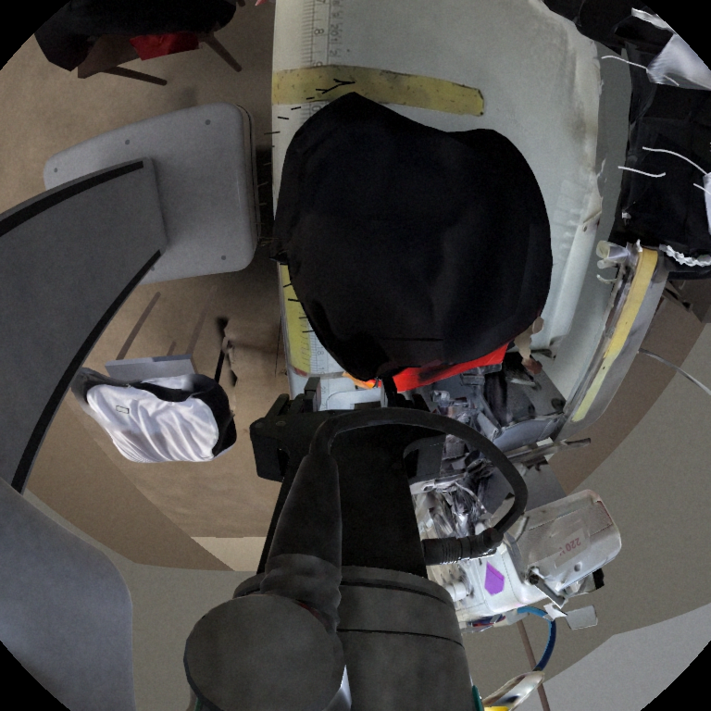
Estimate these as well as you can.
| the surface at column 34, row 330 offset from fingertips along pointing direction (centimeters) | 2.5 |
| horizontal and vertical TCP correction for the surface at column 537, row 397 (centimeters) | right: 18.9 / down: 4.4 |
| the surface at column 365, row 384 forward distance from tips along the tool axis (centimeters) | 7.6 |
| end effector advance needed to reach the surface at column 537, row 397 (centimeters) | 7.3 |
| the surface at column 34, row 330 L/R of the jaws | left |
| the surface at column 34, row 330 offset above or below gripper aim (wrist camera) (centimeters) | up: 4.6 |
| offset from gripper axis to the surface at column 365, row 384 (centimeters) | right: 1.2 / down: 2.7 |
